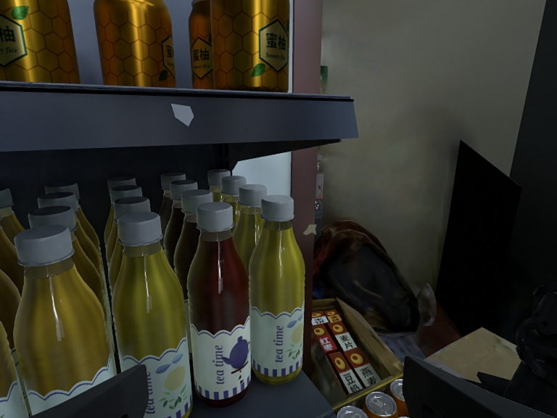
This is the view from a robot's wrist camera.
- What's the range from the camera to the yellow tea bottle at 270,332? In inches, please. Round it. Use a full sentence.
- The yellow tea bottle at 270,332 is at a depth of 13 inches.
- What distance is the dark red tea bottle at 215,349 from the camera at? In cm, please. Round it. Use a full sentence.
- Measured from the camera, the dark red tea bottle at 215,349 is 31 centimeters away.
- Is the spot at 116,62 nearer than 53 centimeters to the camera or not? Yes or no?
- Yes
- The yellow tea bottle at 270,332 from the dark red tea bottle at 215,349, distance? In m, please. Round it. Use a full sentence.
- distance from the yellow tea bottle at 270,332 to the dark red tea bottle at 215,349 is roughly 0.06 meters
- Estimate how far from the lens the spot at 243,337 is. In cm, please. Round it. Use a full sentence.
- In camera coordinates, the spot at 243,337 has a depth of 32 centimeters.
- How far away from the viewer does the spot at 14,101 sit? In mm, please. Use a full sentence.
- The camera is separated from the spot at 14,101 by 154 millimeters.
